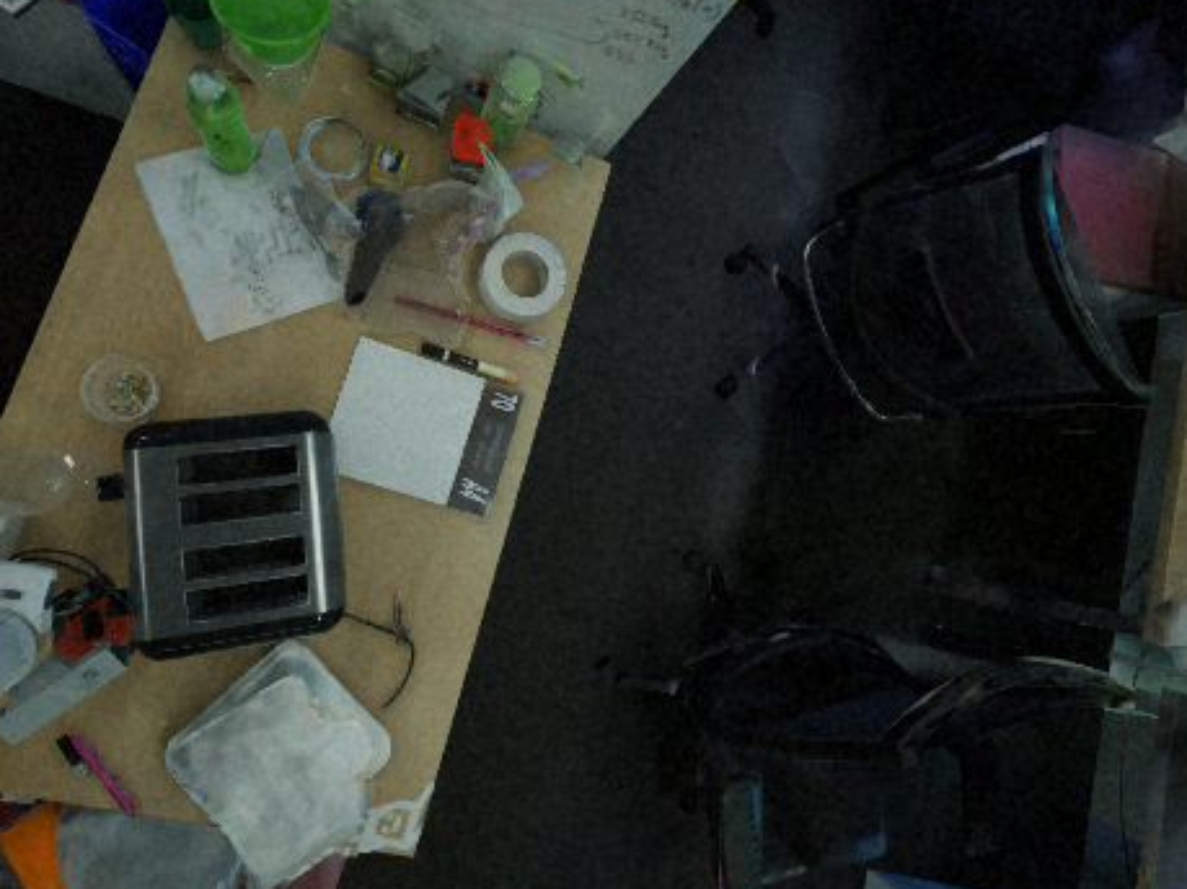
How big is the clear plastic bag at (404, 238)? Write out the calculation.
Actual size ≈ 24.0 cm
Endpoints: (383, 332), (416, 186)
Size in pixels = √((416 − 383)² + (332 − 186)²) = 150 px
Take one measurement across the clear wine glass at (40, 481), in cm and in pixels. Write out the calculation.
Actual size ≈ 7.5 cm
Endpoints: (40, 447), (40, 514)
Size in pixels = 514 − 447 = 67 px
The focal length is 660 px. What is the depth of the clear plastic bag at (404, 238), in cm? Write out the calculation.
Depth = focal length × actual size ÷ size in pixels = 660 × 24.0 ÷ 150 = 105.6 cm
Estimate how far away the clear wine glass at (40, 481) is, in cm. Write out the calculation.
Depth = focal length × actual size ÷ size in pixels = 660 × 7.5 ÷ 67 = 73.9 cm
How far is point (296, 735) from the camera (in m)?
0.895
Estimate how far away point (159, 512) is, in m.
0.786
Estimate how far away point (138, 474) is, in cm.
78.5
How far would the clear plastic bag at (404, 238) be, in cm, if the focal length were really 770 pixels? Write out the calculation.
Depth = focal length × actual size ÷ size in pixels = 770 × 24.0 ÷ 150 = 123.2 cm
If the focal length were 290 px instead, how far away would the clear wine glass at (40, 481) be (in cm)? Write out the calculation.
Depth = focal length × actual size ÷ size in pixels = 290 × 7.5 ÷ 67 = 32.5 cm
